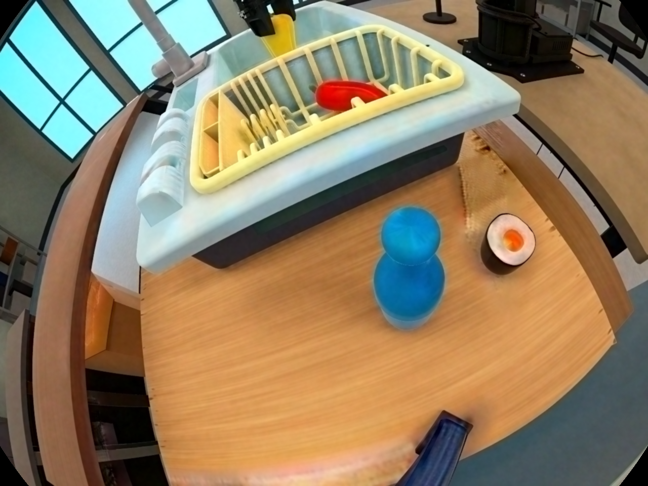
Prompt: i need the depth for the yellow dish rack at <226, 145>
In centimeters, please. No need to be exact.
Response: 15 cm.

Prompt: depth check: the blue bottle at <415, 287> vs the toy faucet at <176, 59>, which is farther
Response: The toy faucet.

Prompt: Pick the nearer of point <277, 115> and point <340, 8>.
Response: Point <277, 115>.

Prompt: Along the optical axis, what's the offset from point <577, 224> to point <477, 63> in centimeters? No need to be exact.
Response: 13 cm.

Prompt: dist the blue bottle at <415, 287> to the toy faucet at <176, 59> in centimeters? No need to be exact.
Response: 37 cm.

Prompt: how far away is the yellow dish rack at <226, 145> from point <460, 62>
In centimeters, please. No need to be exact.
Response: 17 cm.

Prompt: What's the distance to point <346, 142> from the camera position in centimeters? No need to be exact.
Response: 13 cm.

Prompt: What depth does the camera see point <74, 333> at in centimeters? No need to be exact.
Response: 14 cm.

